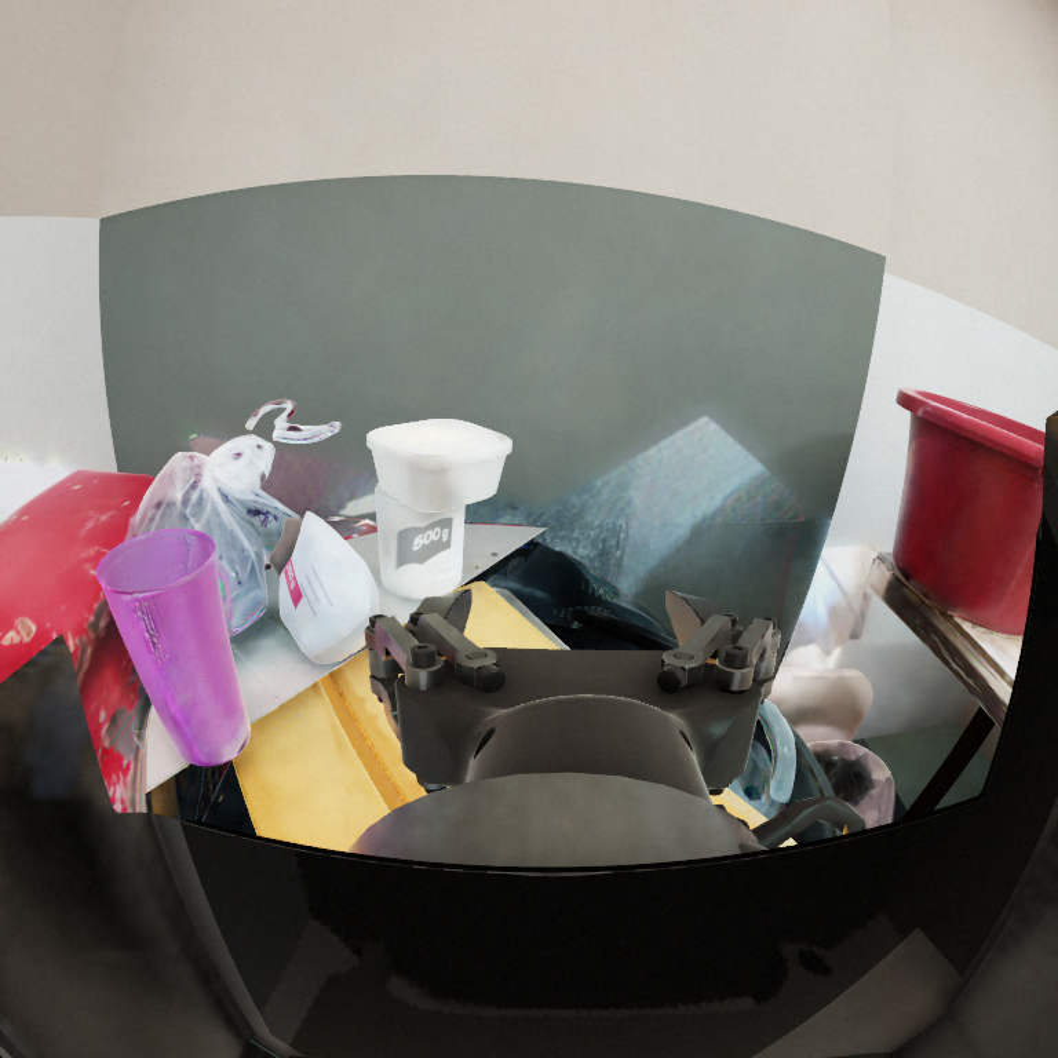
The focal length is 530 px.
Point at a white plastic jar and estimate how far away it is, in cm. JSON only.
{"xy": [418, 485], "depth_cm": 46.3}
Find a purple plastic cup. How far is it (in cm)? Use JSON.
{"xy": [188, 653], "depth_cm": 27.4}
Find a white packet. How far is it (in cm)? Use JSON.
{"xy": [312, 573], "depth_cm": 39.5}
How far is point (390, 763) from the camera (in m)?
0.388
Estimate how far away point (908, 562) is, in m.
0.614
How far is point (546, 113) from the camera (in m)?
0.636
